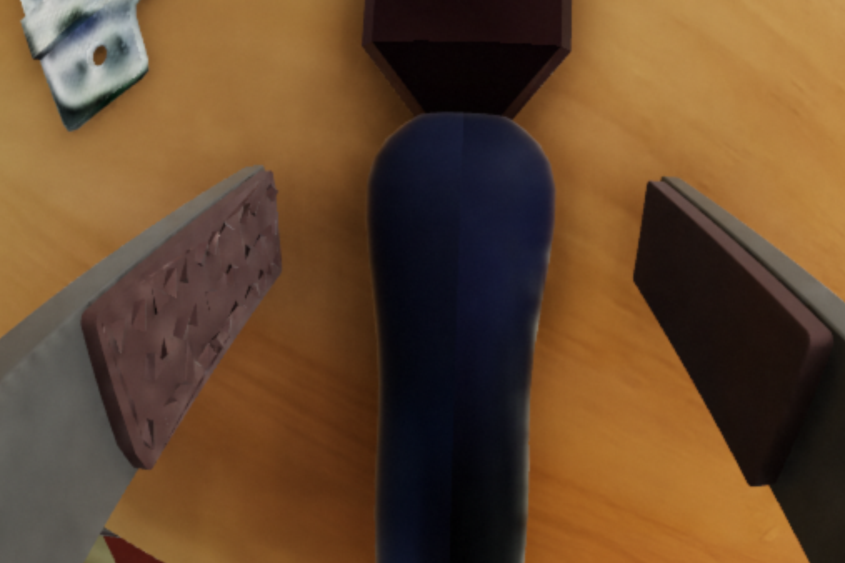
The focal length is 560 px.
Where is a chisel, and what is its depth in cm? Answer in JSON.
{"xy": [452, 358], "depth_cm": 8.9}
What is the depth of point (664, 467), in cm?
13.3
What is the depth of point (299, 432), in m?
0.129
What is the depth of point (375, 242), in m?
0.089
